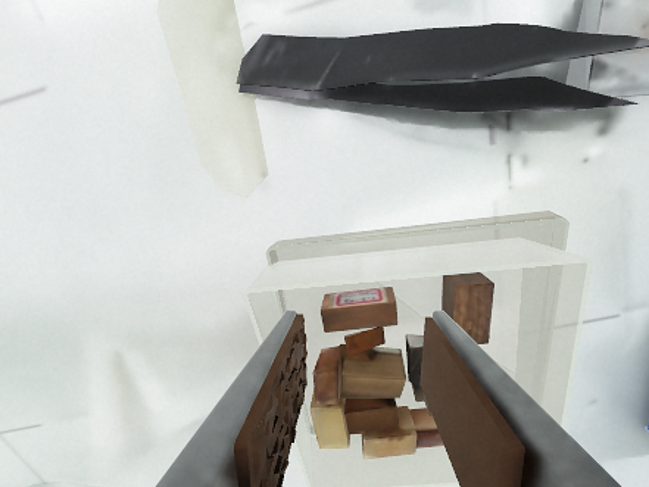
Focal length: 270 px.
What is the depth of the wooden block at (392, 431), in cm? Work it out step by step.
Actual size ≈ 2.8 cm
Opposite edges: (362, 435), (414, 429)
Size in pixels = √((414 − 362)² + (435 − 429)²) = 52 px
Distance from the camera = focal length × actual size ÷ size in pixels = 270 × 2.8 ÷ 52 = 14.5 cm
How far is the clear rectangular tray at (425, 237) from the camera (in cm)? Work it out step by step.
Actual size ≈ 13.3 cm
Opposite edges: (272, 245), (569, 230)
Size in pixels = √((569 − 272)² + (245 − 230)²) = 297 px
Distance from the camera = focal length × actual size ÷ size in pixels = 270 × 13.3 ÷ 297 = 12.1 cm
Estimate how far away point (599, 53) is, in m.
0.09
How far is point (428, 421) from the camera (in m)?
0.14
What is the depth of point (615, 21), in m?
0.08
